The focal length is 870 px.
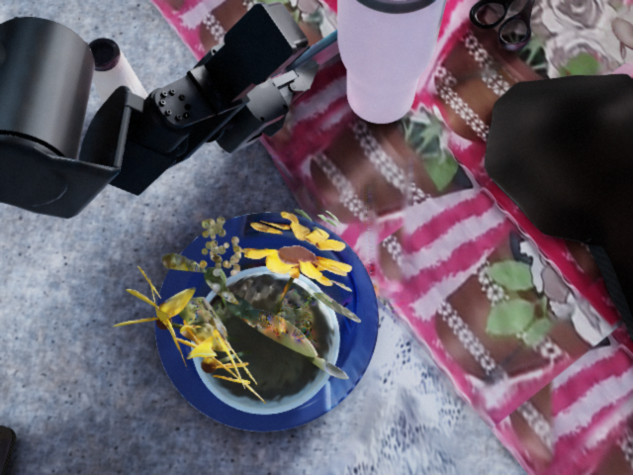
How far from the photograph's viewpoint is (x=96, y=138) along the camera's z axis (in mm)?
660

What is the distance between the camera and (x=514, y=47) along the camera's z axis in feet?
2.90

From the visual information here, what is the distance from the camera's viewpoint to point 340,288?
80.4cm

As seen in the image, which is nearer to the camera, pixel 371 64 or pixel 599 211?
pixel 371 64

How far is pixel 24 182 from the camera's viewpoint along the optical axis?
1.957 feet

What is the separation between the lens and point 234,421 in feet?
2.48

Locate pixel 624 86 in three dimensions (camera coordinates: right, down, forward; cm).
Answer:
(30.7, -15.0, 86.7)

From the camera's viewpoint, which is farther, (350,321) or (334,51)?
(334,51)

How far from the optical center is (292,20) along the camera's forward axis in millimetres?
649

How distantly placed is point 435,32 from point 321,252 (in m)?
0.22

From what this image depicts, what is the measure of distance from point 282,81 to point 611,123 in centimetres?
32.6

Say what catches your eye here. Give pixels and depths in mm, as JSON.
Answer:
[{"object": "lilac lidded tumbler", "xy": [377, 58], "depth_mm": 726}, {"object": "black handled scissors", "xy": [524, 13], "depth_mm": 894}, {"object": "flower pot", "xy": [266, 358], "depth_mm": 707}]

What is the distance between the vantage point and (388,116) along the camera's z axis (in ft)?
2.78

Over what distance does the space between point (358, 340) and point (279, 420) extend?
0.323 feet

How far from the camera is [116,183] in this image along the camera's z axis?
68.9 centimetres

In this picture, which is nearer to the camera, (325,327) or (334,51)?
(325,327)

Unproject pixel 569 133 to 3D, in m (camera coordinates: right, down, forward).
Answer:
(0.246, -0.102, 0.846)

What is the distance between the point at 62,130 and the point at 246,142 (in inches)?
7.85
